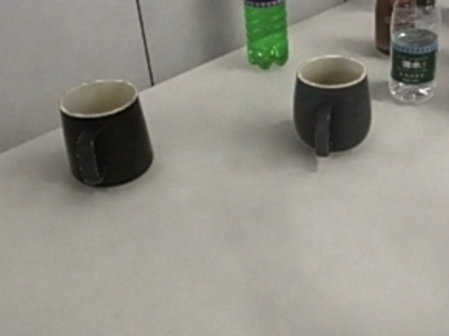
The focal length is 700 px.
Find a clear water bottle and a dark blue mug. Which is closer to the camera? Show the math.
Clear water bottle: at (415, 48), depth ≈ 85.7 cm
Dark blue mug: at (337, 120), depth ≈ 77.5 cm
Depths: 77.5 < 85.7
Closer: dark blue mug
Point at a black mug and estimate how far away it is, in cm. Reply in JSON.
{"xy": [88, 119], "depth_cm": 72.0}
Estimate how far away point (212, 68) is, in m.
1.01
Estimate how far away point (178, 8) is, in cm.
95.6
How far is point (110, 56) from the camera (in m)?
0.90
